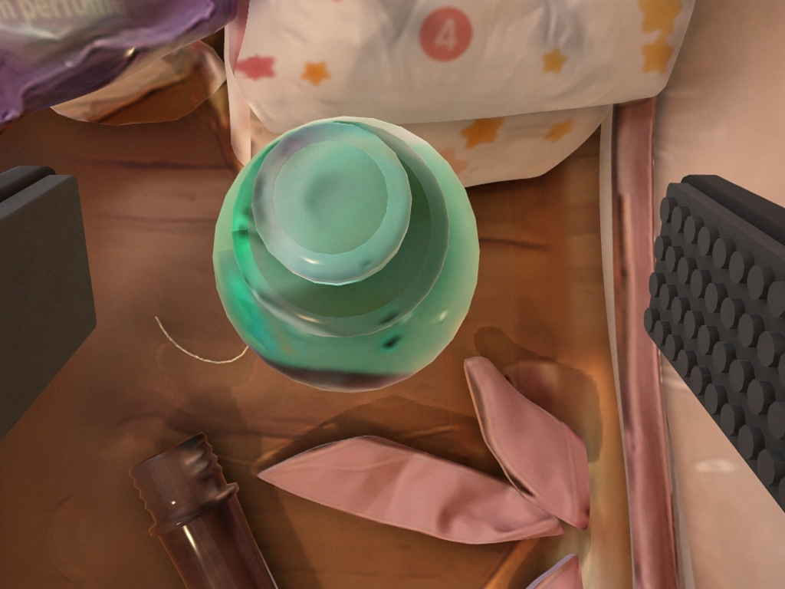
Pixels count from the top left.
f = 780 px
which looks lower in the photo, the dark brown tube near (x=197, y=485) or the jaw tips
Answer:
the dark brown tube near (x=197, y=485)
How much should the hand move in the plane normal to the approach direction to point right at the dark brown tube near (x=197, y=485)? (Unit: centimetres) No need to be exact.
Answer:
6 centimetres left, 12 centimetres down
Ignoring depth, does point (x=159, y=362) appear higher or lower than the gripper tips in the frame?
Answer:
lower
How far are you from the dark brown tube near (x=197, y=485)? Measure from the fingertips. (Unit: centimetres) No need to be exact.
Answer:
approximately 17 centimetres
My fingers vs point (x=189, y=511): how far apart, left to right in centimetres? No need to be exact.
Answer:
6 centimetres left
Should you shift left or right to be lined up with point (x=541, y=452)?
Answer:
right
